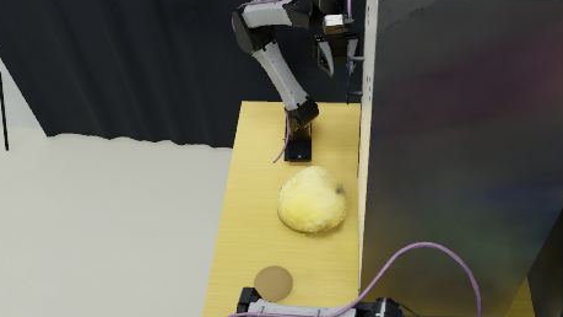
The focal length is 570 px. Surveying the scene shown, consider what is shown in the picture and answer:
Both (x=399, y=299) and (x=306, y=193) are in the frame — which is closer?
(x=399, y=299)

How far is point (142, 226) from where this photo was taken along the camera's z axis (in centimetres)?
253.8

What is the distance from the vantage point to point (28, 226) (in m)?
2.587

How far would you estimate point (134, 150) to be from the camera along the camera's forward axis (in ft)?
9.301

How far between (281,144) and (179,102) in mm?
960

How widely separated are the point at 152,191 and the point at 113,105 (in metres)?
0.448

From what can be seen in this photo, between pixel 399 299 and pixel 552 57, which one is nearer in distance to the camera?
pixel 552 57

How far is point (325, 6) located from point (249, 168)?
24.12 inches

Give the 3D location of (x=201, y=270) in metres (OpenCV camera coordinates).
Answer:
(-0.330, 0.466, 2.370)

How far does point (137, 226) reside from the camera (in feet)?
8.332

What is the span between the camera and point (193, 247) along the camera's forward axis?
244.7 centimetres

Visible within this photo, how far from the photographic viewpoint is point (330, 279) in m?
1.469

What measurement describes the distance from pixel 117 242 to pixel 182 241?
0.285m

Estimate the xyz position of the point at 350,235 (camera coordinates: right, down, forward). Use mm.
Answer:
(187, 209, 1550)

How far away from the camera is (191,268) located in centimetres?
238.2

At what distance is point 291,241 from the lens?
5.093 feet

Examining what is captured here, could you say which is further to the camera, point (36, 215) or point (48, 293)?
point (36, 215)
